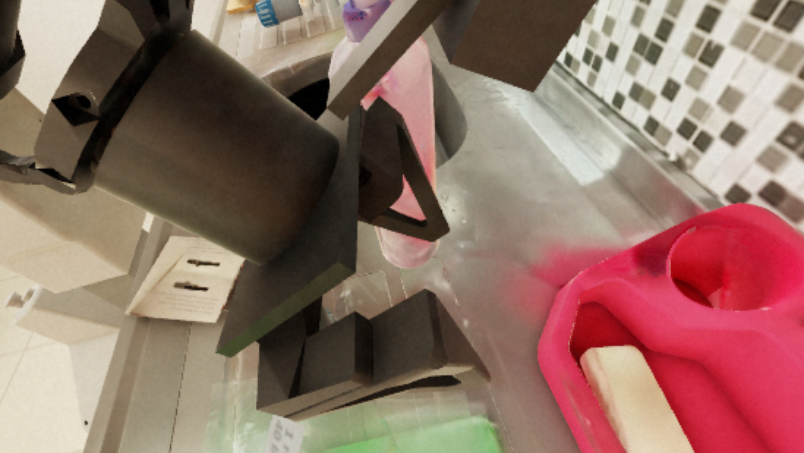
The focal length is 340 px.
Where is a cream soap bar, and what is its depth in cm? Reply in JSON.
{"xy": [645, 425], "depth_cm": 20.0}
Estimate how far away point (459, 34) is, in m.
0.075
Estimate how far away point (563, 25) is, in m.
0.071
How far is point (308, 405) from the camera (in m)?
0.105
